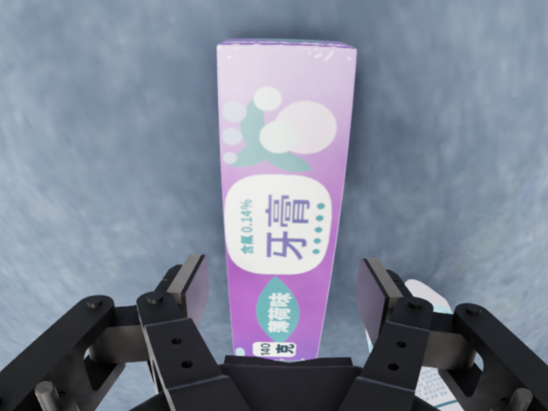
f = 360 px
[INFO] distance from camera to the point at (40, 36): 15.0 cm
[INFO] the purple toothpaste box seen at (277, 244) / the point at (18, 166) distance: 17.0 cm
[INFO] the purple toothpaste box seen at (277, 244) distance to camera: 17.0 cm
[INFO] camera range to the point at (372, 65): 16.1 cm
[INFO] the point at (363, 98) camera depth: 17.0 cm
